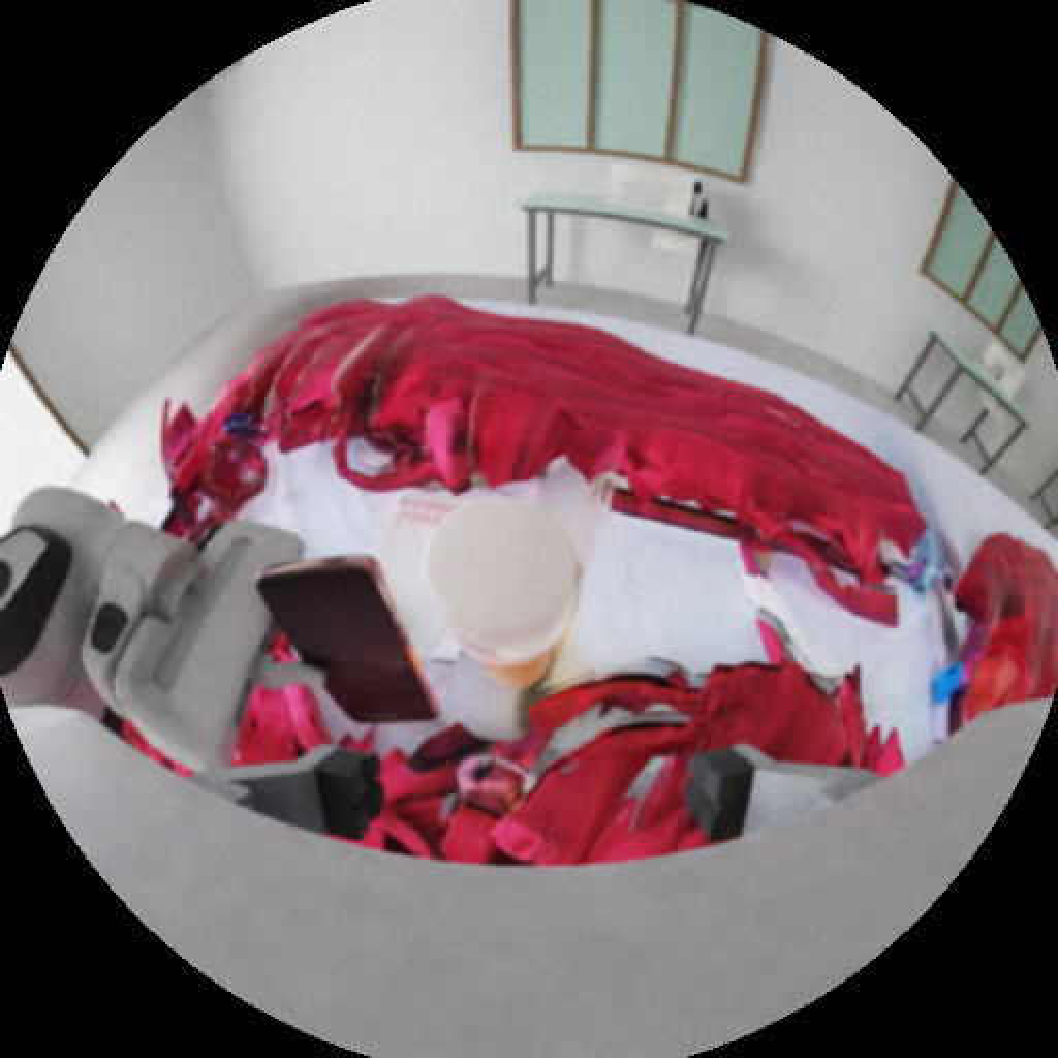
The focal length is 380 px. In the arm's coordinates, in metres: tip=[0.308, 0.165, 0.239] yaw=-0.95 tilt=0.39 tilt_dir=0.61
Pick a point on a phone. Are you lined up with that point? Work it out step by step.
Phone: pixel (360, 682)
Where the gripper would land: (532, 756)
Error right in the image ≈ -0.118 m
Error up in the image ≈ 0.044 m
Image right, in the arm's axes = (cos(yaw), sin(yaw)) = (cos(-0.95), sin(-0.95)) = (0.582, -0.813)
Image up, in the arm's axes = (-sin(yaw), cos(yaw)) = (0.813, 0.582)
Move = error right · image right + error up · image up = -0.118 · (0.582, -0.813) + 0.044 · (0.813, 0.582) = (-0.033, 0.122) m
Goal = tip + move = (0.308, 0.165) + (-0.033, 0.122) = (0.275, 0.287) m
Distance to move = √((-0.033)² + 0.122²) = 0.126 m
Lined up (within 0.02 m)? 0.126 ≥ 0.02, so no
